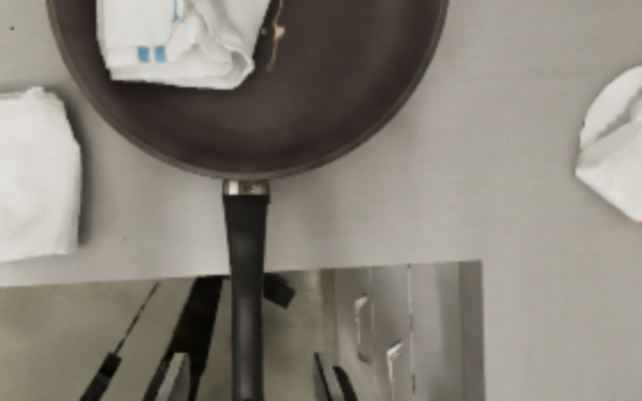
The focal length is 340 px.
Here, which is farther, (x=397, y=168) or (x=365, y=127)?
(x=397, y=168)

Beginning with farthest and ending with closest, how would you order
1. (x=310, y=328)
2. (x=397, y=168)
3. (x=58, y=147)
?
(x=310, y=328) → (x=397, y=168) → (x=58, y=147)

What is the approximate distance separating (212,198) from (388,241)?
0.581 feet

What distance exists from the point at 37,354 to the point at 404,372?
4.375ft

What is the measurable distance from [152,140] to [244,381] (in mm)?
194

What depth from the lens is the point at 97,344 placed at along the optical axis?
119.6cm

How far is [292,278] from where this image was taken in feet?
4.308

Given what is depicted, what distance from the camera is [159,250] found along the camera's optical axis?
1.019ft

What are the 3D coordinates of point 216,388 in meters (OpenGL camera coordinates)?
(-0.427, -0.710, -1.319)

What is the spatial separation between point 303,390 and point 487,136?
1.318 metres

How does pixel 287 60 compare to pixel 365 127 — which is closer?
pixel 365 127

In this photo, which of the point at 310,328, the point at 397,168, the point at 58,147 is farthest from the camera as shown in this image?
the point at 310,328

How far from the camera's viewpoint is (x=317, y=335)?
1.368 m

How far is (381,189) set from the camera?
347mm

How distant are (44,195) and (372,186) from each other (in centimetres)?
30.2

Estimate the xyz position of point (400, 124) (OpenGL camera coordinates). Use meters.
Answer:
(0.068, 0.075, -0.341)

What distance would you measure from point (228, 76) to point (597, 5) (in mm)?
353

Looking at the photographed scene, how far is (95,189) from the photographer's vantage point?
0.288m

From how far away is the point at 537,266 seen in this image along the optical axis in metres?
0.392

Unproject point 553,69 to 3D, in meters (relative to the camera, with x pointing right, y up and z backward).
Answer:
(0.210, 0.128, -0.363)

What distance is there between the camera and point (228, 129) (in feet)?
0.992

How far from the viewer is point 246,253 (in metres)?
0.256
